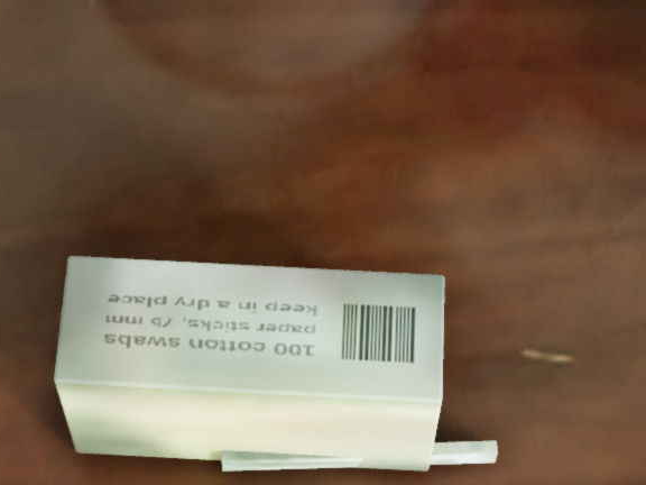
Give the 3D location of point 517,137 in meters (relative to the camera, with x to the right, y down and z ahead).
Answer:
(0.061, -0.033, 0.601)

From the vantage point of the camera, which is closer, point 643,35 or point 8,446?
point 8,446

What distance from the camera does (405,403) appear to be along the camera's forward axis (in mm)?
503

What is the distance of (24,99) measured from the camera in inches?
23.79

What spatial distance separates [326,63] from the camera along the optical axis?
2.006 feet

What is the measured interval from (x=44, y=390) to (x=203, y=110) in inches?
4.12

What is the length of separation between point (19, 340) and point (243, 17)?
0.131 metres

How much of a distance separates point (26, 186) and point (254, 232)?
72mm

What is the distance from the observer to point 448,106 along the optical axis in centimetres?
60.5

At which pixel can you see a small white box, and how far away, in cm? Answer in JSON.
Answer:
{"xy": [203, 389], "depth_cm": 50.2}

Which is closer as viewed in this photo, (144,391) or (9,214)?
(144,391)

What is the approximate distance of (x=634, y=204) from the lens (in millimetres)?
591

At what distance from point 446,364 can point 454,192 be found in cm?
5.7

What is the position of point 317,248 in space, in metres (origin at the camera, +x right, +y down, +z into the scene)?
(-0.002, 0.002, 0.583)

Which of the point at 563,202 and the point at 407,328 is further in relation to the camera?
the point at 563,202

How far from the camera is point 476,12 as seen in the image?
0.621m

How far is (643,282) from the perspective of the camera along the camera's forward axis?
57.9cm

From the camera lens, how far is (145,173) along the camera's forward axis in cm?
59.3
